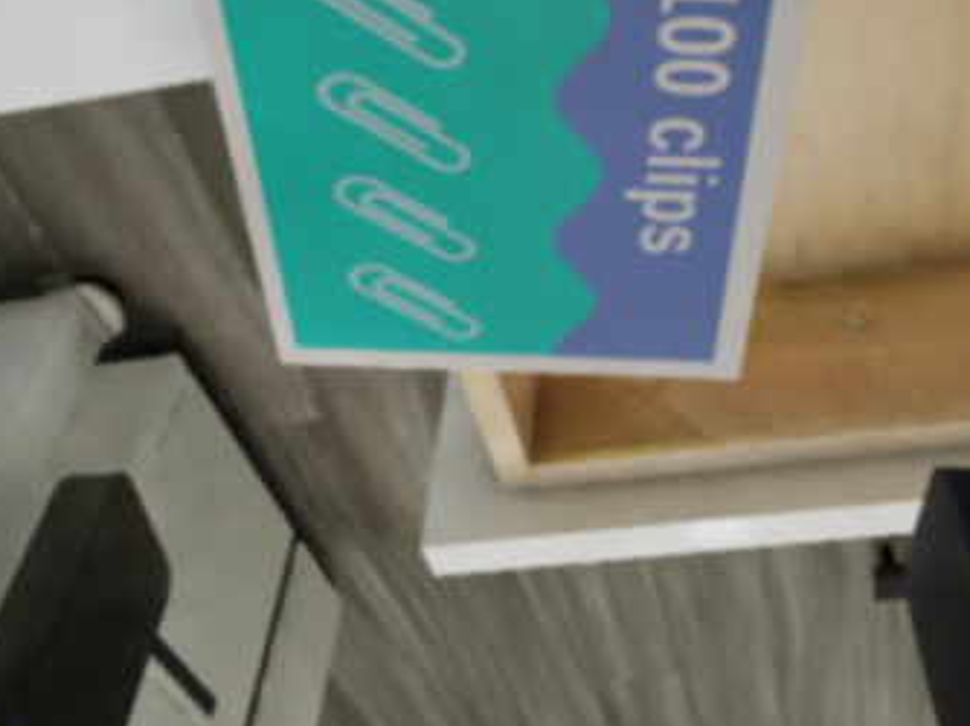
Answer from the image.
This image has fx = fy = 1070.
Prompt: Gripper pointing at the surface at column 466, row 166 with under 4 centimeters of offset from its axis?
Response: Yep.

Prompt: How far ahead along the tool axis is the surface at column 466, row 166 from the TCP?
Response: 2.8 centimeters.

